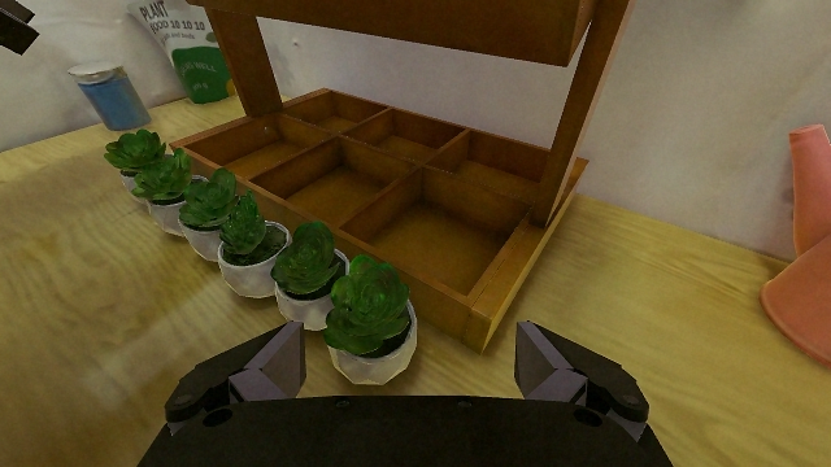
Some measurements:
the green succulent @ 369,328 lateral offset from the gripper axis (meters) ... 0.027 to the left
viewer distance to the green succulent @ 369,328 (meters) ... 0.199
L/R offset from the gripper to the spot at pixel 705,423 (meters) ... 0.193 to the right
finger alignment to the spot at pixel 420,160 (meters) ... 0.009 to the right / 0.114 up
